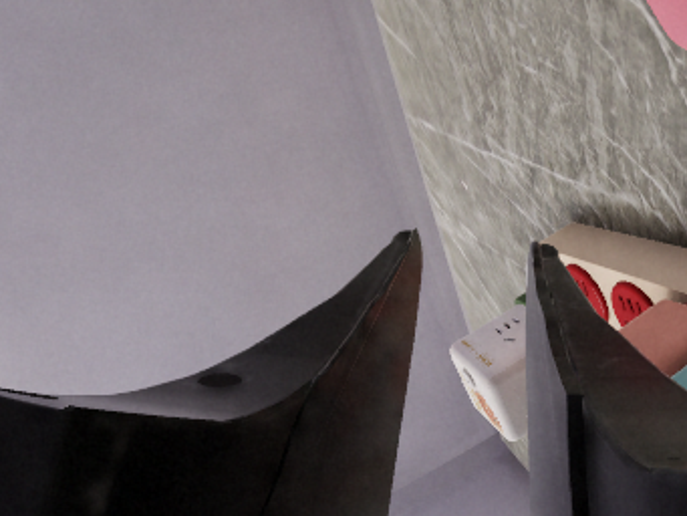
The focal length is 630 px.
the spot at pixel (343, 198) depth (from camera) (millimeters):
616
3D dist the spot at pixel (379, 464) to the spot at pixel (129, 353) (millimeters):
546
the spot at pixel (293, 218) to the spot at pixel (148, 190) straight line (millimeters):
145
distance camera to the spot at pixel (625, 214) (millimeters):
285
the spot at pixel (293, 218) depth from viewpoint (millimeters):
605
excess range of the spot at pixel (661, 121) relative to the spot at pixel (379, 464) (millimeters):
114
